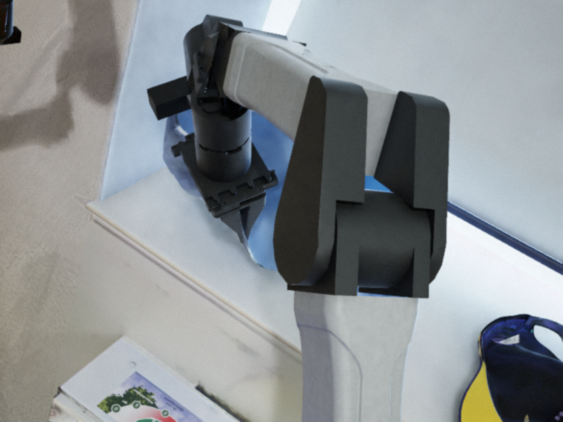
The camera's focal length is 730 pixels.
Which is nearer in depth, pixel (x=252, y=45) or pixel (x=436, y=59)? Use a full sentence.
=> Comparing pixel (x=252, y=45) with pixel (x=436, y=59), the nearer to the camera is pixel (x=252, y=45).
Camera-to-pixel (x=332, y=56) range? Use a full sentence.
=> Looking through the camera, pixel (x=332, y=56) is about 107.8 cm away.
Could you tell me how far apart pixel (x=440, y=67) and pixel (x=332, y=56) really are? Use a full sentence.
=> Pixel (x=332, y=56) lies at a distance from pixel (x=440, y=67) of about 16.0 cm.
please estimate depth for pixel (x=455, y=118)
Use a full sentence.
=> Seen from the camera, pixel (x=455, y=118) lies at a depth of 104.1 cm.
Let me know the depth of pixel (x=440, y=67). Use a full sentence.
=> Pixel (x=440, y=67) sits 101.7 cm from the camera.
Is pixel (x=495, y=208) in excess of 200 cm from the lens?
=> No.
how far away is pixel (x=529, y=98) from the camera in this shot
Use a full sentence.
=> The distance between the lens and pixel (x=529, y=98) is 98.4 cm.
